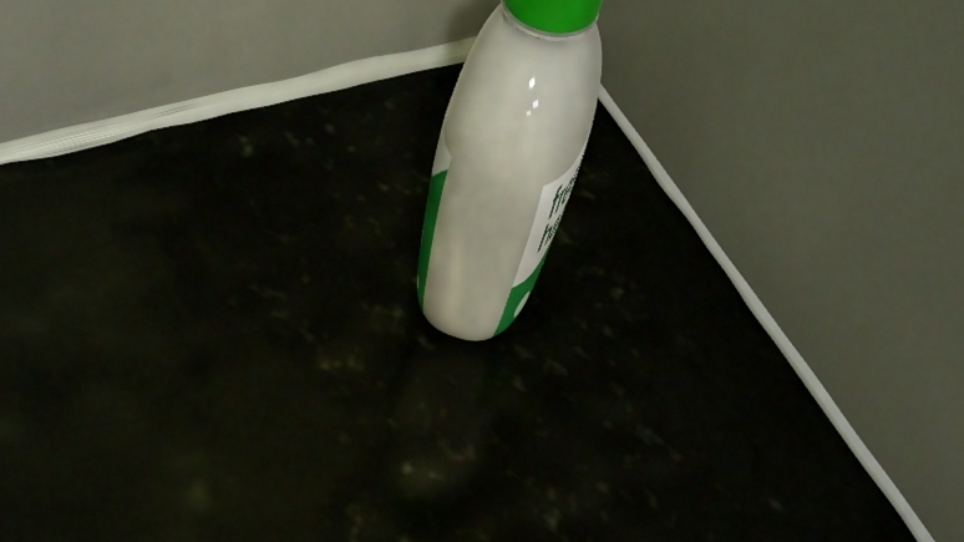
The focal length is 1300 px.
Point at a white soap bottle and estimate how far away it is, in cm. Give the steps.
Pixel: (491, 131)
Opposite edges: (436, 151), (571, 189)
Span in the image = √((571 − 436)² + (189 − 151)²) = 140 px
Real span ≈ 4.5 cm
Distance from the camera = focal length × real span ÷ span in the image = 1300 × 4.5 ÷ 140 = 41.8 cm
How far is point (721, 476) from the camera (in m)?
0.454
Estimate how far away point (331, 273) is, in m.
0.489
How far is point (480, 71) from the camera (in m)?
0.389
